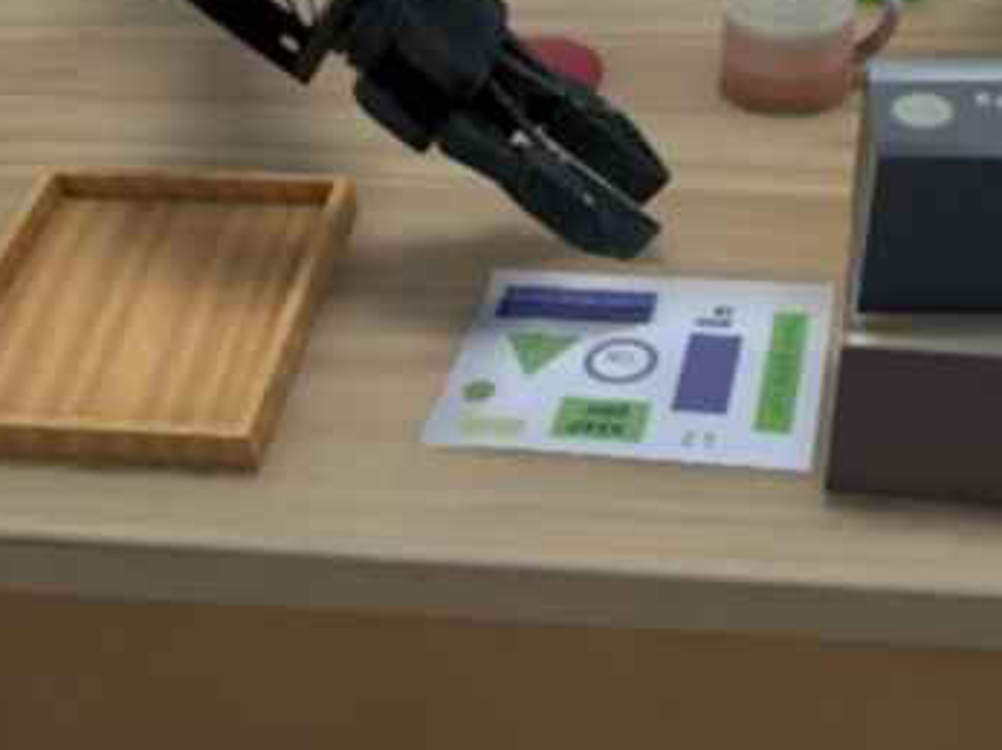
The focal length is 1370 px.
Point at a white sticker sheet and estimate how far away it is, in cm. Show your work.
Position in the image: (522, 395)
Edge pixels: (457, 352), (821, 379)
Apparent size = sqrt((821 - 457)^2 + (379 - 352)^2) = 365 px
Actual size: about 19.4 cm
Depth = focal length * actual size / apparent size = 1370 * 19.4 / 365 = 72.8 cm
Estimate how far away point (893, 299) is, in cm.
59.4
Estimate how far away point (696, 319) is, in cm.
74.0
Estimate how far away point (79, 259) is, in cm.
79.4
